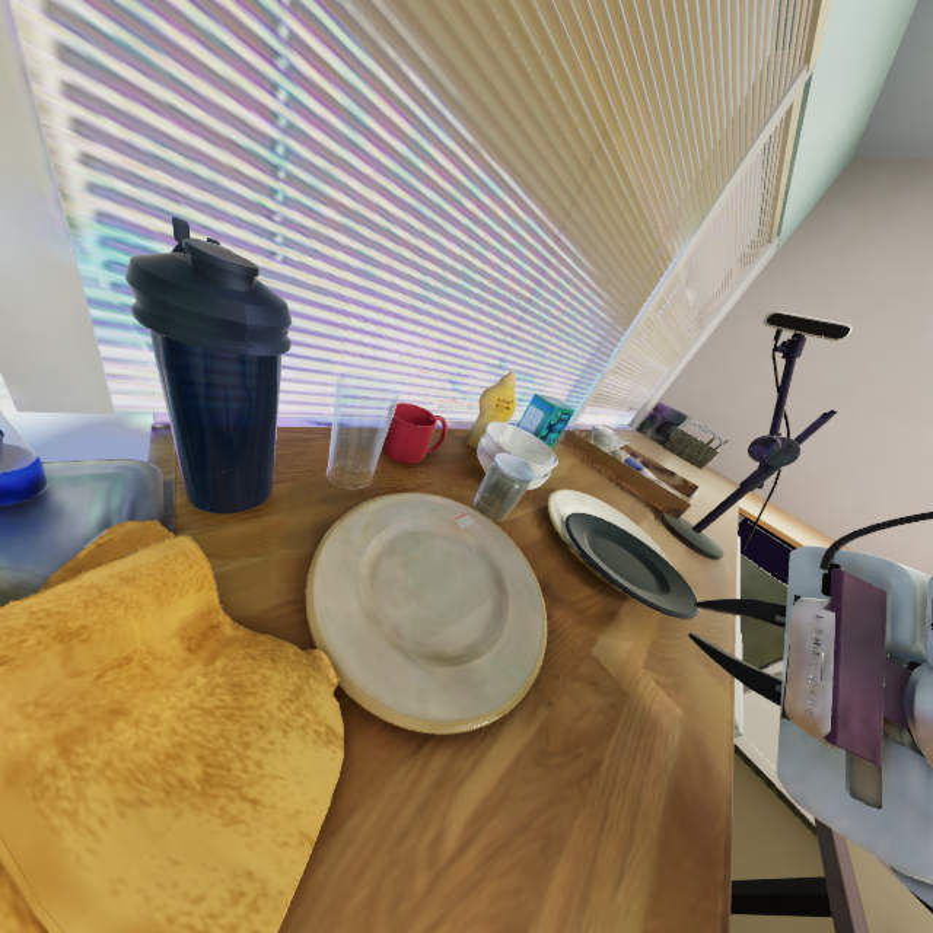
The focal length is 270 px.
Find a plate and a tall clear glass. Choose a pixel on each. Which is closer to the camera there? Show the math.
Plate: pixel (438, 627), depth ≈ 26.7 cm
Tall clear glass: pixel (362, 424), depth ≈ 32.1 cm
Depths: 26.7 < 32.1
Answer: plate
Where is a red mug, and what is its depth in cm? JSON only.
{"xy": [410, 426], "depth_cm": 43.1}
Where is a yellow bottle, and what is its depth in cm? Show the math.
Location: (493, 404)
Opposite edges: (478, 403), (511, 416)
Span in pixels = √((511 − 478)² + (416 − 403)²) = 35 px
Actual span ≈ 7.9 cm
Depth = focal length × actual span / span in pixels = 270 × 7.9 / 35 = 60.9 cm
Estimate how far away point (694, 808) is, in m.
0.234
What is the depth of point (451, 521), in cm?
38.2
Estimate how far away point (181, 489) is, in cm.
28.5
